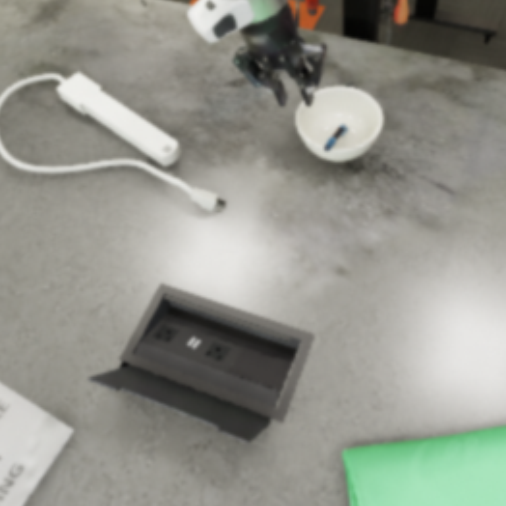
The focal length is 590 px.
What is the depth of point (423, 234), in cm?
83.3
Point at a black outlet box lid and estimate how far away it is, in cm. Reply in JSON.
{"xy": [120, 379], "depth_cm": 69.0}
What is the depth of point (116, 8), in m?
1.170
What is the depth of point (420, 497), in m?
0.622
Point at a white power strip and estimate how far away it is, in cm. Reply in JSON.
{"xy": [128, 124], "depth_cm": 94.9}
